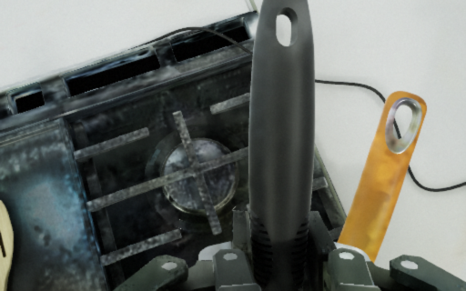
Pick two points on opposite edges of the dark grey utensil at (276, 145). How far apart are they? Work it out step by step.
Physical size ≈ 2.4 cm
Edge pixels: (248, 145), (314, 145)
Size in pixels = 314 - 248 = 66 px
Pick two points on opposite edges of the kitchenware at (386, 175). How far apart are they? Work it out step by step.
Physical size ≈ 2.8 cm
Edge pixels: (364, 168), (404, 181)
Size in pixels = √((404 - 364)² + (181 - 168)²) = 42 px
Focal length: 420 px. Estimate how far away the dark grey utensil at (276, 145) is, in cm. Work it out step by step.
Depth = focal length × physical size / size in pixels = 420 × 2.4 / 66 = 15.3 cm
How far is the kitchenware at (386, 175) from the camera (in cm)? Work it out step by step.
Depth = focal length × physical size / size in pixels = 420 × 2.8 / 42 = 28.0 cm
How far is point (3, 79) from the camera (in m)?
0.536
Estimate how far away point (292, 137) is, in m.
0.148
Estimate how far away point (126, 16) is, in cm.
56.0
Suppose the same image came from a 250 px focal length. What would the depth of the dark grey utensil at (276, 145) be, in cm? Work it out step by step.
Depth = focal length × physical size / size in pixels = 250 × 2.4 / 66 = 9.1 cm
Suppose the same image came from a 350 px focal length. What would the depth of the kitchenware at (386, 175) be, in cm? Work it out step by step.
Depth = focal length × physical size / size in pixels = 350 × 2.8 / 42 = 23.3 cm
